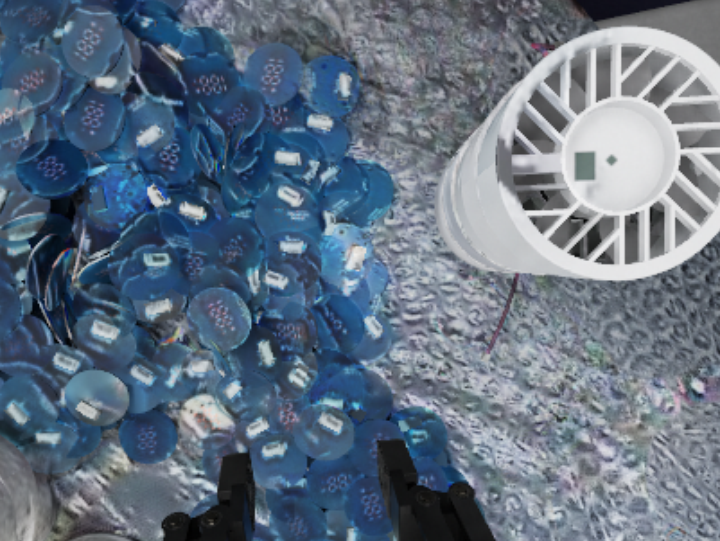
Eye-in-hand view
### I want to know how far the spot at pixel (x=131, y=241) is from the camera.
Depth: 26.3 cm.

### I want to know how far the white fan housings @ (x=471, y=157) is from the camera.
Depth: 21.2 cm.

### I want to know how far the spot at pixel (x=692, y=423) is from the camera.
Depth: 31.3 cm.

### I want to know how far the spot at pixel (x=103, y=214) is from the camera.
Depth: 27.0 cm.

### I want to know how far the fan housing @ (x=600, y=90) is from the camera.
Depth: 19.5 cm.

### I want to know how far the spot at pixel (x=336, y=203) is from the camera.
Depth: 30.1 cm.

